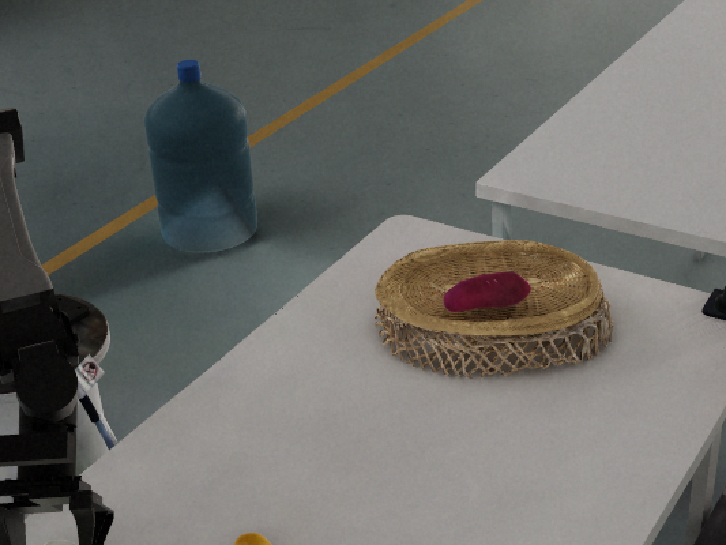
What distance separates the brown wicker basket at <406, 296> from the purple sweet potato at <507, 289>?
The 3D distance between the brown wicker basket at <406, 296> and the purple sweet potato at <507, 289> comes to 0.5 ft.

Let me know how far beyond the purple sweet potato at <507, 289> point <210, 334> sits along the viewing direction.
How much farther point <210, 334> is than the purple sweet potato at <507, 289> from the camera: 4.8 ft.

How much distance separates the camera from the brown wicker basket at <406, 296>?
The distance between the camera and the brown wicker basket at <406, 296> comes out to 5.2 ft.

